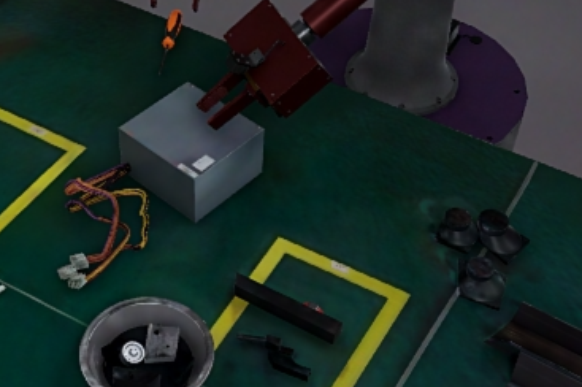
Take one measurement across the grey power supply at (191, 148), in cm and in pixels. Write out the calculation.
True size ≈ 18.0 cm
Opposite edges: (141, 112), (242, 185)
Apparent size = √((242 − 141)² + (185 − 112)²) = 125 px
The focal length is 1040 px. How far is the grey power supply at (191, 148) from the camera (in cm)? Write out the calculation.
Depth = focal length × true size ÷ apparent size = 1040 × 18.0 ÷ 125 = 149.8 cm
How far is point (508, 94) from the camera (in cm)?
231.9
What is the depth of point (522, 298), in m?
1.35
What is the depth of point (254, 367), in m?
1.29
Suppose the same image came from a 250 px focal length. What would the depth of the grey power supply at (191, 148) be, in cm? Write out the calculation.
Depth = focal length × true size ÷ apparent size = 250 × 18.0 ÷ 125 = 36.0 cm
